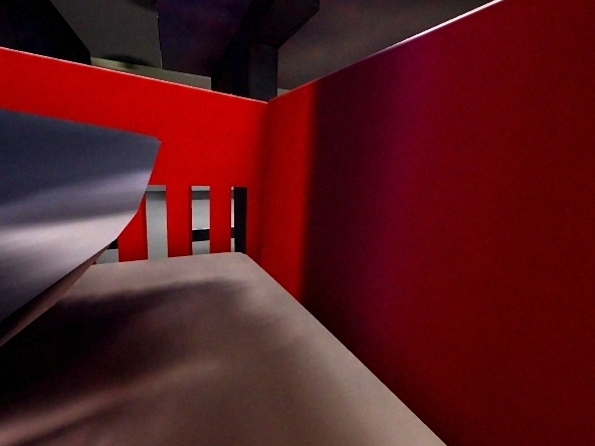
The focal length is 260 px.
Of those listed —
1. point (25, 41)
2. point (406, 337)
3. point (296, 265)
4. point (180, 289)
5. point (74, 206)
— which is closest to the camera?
point (74, 206)

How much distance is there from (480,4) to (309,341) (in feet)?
1.203

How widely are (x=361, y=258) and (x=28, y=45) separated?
13.77 inches

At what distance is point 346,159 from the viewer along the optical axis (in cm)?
9.0

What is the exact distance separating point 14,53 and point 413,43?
0.140 metres

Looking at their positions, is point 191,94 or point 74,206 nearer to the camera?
point 74,206

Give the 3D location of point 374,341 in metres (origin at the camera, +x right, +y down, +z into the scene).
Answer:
(0.023, 0.035, 0.078)

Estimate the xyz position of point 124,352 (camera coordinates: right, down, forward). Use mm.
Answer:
(-42, 31, 64)

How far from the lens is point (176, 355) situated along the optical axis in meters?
0.063

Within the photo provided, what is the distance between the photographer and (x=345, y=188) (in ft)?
0.296

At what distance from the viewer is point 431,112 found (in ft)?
0.209

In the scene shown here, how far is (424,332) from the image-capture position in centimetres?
6.4

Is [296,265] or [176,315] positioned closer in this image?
[176,315]

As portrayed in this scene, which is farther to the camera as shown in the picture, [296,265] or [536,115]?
[296,265]

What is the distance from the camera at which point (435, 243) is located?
0.062 metres

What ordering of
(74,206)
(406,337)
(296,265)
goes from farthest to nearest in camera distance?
(296,265)
(406,337)
(74,206)

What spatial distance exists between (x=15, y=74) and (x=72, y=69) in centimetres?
1.8

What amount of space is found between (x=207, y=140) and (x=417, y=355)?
127mm

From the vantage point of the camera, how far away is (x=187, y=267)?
0.372ft

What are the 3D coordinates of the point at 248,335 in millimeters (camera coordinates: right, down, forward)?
(-13, 31, 72)

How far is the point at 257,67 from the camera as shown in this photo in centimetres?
30.9

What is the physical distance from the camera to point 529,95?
0.156 feet

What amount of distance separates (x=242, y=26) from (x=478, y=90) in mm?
344
